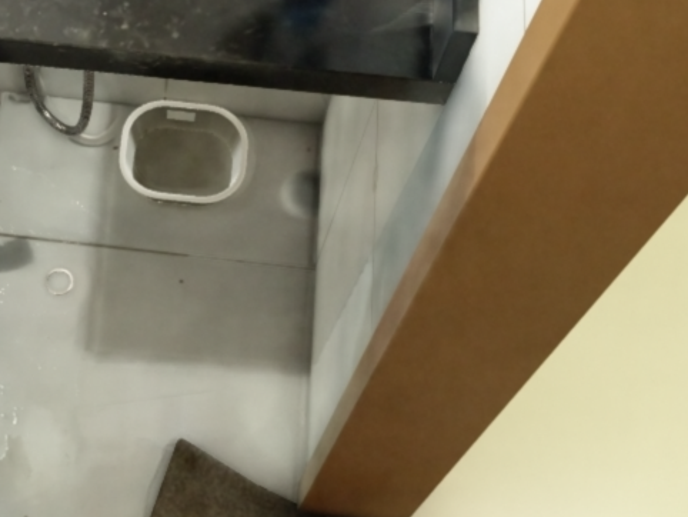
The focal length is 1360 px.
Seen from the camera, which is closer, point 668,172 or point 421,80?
point 668,172

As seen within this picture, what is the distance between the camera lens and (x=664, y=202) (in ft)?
3.280

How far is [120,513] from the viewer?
181.0 cm

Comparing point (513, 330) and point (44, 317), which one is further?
point (44, 317)

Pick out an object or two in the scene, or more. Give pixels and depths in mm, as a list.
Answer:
- white tub (207, 157): 2060 mm

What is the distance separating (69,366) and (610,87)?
1.188 metres

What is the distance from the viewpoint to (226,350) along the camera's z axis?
1.934 metres

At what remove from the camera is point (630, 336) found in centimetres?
204.2

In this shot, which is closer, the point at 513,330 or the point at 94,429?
the point at 513,330

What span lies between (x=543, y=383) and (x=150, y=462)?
57.7cm

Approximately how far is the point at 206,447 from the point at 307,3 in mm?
868

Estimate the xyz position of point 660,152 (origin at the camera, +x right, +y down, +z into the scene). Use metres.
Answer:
(0.213, -0.072, 0.937)

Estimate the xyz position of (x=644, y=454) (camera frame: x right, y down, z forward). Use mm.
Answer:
(426, 279, 1966)

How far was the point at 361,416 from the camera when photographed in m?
1.464

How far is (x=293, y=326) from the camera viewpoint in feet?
6.448

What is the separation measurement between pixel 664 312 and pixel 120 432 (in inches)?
32.58

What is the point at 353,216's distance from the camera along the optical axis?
167.6 cm

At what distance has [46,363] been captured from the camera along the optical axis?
188.5 cm
